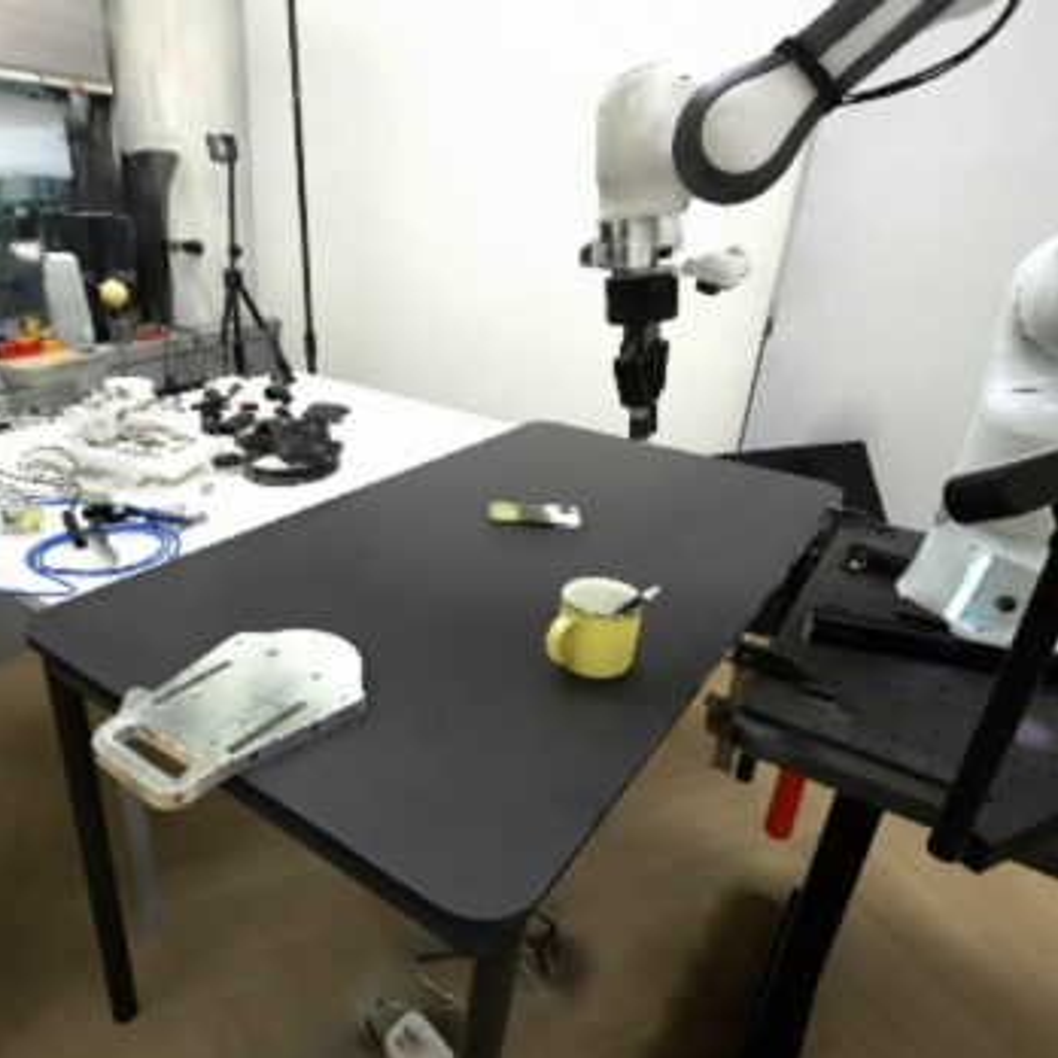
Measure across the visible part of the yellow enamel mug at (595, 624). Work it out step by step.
Real size ≈ 12.2 cm
Edges: (582, 674), (608, 577)
Size in the image = sqrt((608 - 582)^2 + (674 - 577)^2) = 100 px
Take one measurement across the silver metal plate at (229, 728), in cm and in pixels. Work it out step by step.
Real size ≈ 28.5 cm
Edges: (108, 772), (352, 645)
Size in the image = sqrt((352 - 108)^2 + (772 - 645)^2) = 275 px
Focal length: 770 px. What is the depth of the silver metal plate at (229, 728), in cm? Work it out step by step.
Depth = focal length * real size / size in the image = 770 * 28.5 / 275 = 79.8 cm
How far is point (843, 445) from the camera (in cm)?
212.9
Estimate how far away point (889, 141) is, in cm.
187.6
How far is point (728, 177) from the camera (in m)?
0.645
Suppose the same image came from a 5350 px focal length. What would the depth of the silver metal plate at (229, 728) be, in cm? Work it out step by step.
Depth = focal length * real size / size in the image = 5350 * 28.5 / 275 = 554.5 cm
